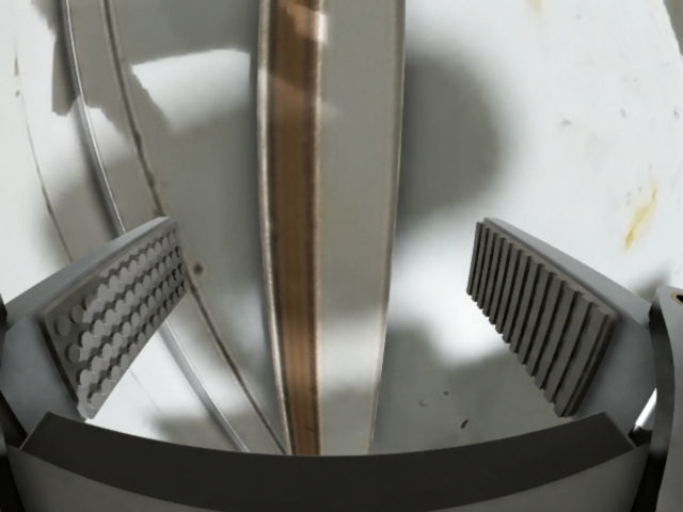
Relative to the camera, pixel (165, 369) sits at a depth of 16.1 cm.
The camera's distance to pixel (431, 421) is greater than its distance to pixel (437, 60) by 6.6 cm.
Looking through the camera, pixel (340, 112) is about 10.2 cm away.
